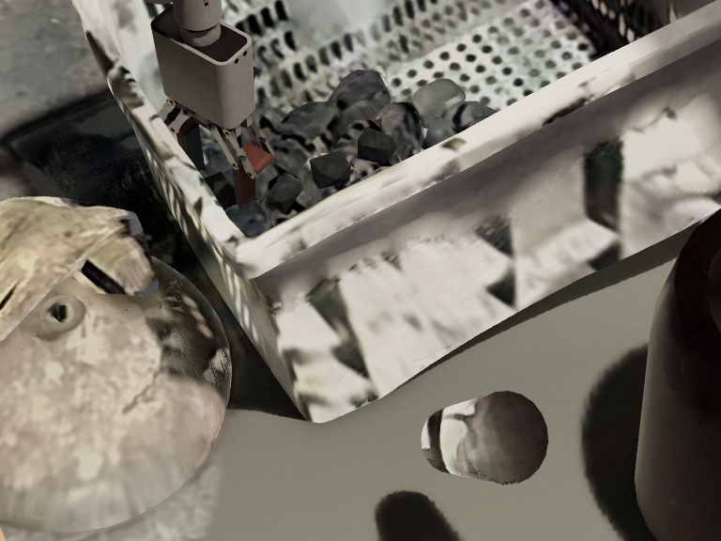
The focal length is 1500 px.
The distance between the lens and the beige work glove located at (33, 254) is 1.30 meters.
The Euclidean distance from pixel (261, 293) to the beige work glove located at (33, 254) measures 0.23 meters.
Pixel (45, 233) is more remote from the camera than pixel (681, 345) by 0.19 meters.
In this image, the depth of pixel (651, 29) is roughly 1.44 meters.
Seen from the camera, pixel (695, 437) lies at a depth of 1.13 meters.
